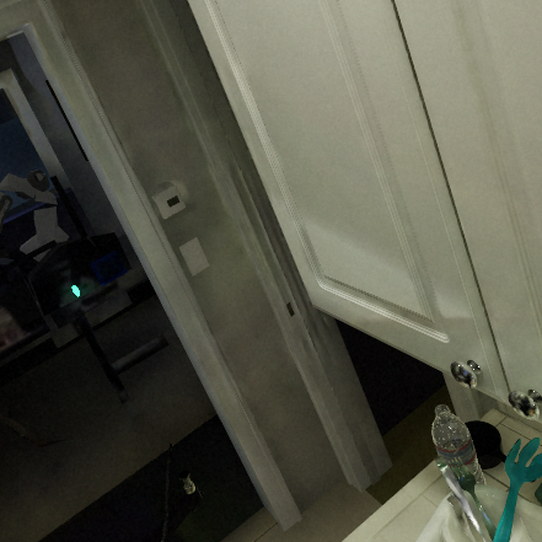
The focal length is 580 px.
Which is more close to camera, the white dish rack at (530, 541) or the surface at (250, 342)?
the white dish rack at (530, 541)
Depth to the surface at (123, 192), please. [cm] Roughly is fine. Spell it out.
one hundred seventy-five centimetres
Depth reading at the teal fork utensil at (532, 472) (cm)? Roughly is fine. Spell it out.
ninety-five centimetres
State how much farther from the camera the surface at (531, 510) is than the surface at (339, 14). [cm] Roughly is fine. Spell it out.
forty-one centimetres
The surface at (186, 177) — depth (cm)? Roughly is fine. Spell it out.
one hundred eighty-five centimetres
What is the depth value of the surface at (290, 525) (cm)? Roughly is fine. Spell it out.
two hundred thirty-seven centimetres
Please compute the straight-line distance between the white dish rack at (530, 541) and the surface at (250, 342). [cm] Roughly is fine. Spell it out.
one hundred twenty-seven centimetres
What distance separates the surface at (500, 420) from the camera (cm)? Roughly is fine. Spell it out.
one hundred twenty-four centimetres
